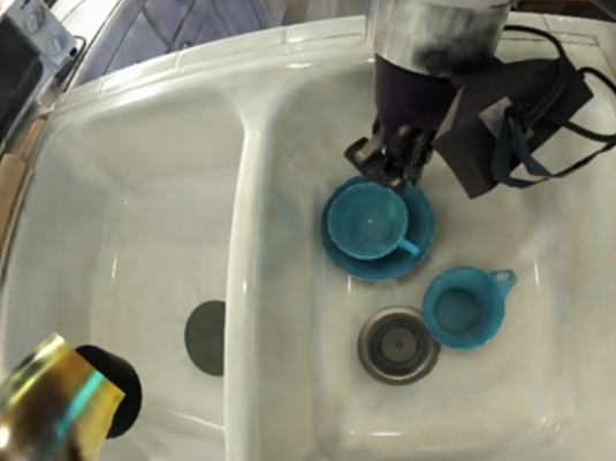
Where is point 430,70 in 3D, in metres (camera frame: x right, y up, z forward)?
(0.062, 0.083, 0.154)

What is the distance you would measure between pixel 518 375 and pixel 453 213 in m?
0.239

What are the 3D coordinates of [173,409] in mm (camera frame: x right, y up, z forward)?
(-217, -281, 454)

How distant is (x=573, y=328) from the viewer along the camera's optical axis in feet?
1.014

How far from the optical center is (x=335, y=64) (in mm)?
311

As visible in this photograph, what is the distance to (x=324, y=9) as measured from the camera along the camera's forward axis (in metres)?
1.655

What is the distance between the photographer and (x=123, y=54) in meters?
0.600

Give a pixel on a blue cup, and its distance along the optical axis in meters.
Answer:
(455,315), 0.392 meters

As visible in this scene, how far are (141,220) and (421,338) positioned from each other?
51.1 centimetres

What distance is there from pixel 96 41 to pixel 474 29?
0.677 metres

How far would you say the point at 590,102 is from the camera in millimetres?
243

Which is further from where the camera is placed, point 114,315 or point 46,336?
point 114,315

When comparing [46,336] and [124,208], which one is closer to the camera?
[46,336]

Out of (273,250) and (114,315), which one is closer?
(273,250)

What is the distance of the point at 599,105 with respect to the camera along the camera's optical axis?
23.1cm

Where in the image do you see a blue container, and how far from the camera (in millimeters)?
(367, 213), 458 millimeters

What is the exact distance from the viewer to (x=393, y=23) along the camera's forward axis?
0.498 feet

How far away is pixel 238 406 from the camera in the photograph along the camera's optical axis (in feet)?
0.855

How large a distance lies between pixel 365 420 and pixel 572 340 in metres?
0.279
